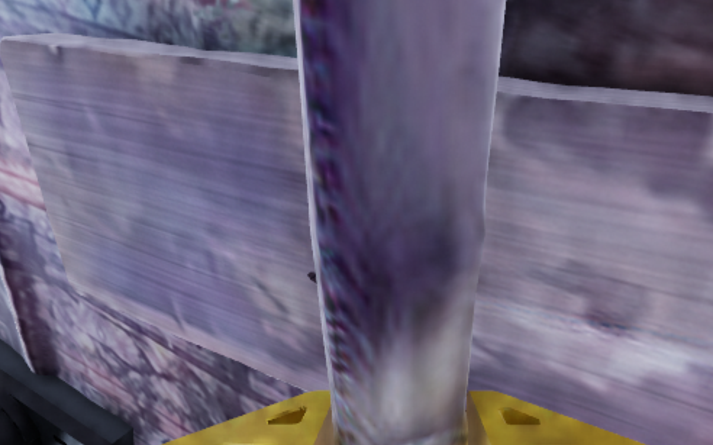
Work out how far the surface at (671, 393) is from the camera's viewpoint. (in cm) About 12.4 centimetres.
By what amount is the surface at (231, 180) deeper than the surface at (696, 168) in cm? About 7.6 centimetres.
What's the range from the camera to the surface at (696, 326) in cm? About 11.5 centimetres.
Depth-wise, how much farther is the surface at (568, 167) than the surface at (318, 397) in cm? About 2.9 centimetres.
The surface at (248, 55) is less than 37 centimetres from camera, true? Yes.
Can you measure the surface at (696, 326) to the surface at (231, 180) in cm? About 13.9 centimetres.
